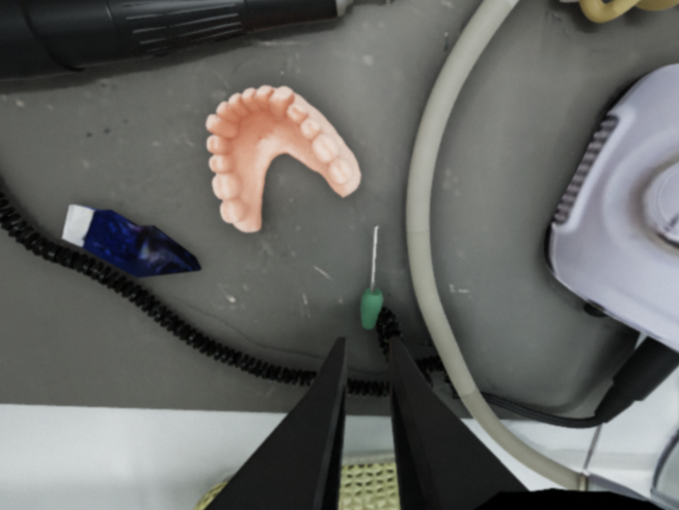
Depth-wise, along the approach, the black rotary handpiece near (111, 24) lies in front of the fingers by 48 mm.
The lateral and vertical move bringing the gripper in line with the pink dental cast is 35 mm left and 64 mm up.
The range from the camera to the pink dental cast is 146 mm.
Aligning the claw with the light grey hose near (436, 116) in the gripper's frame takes 28 mm right and 71 mm up.
